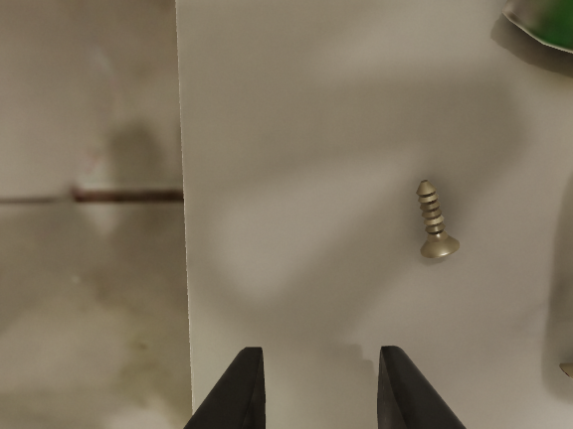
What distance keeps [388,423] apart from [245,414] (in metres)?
0.023

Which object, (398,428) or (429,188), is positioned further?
(429,188)

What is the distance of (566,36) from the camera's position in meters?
0.115

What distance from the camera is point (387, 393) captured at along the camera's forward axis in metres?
0.096

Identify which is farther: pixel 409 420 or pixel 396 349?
pixel 396 349

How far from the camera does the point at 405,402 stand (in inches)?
3.37

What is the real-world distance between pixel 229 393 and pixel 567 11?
0.269 ft

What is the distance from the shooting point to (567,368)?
0.153 m

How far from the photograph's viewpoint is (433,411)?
0.272 feet

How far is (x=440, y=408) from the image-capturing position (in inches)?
3.29

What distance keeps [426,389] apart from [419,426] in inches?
0.41

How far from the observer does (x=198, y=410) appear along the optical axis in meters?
0.085

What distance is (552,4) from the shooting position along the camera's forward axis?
0.368 ft

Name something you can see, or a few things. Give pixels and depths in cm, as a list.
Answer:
- loose screw (439, 244): 13.4 cm

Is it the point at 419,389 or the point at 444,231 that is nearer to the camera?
the point at 419,389

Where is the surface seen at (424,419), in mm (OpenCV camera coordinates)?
(16, 24, 81)

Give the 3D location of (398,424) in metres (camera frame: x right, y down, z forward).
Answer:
(0.014, 0.026, 0.086)
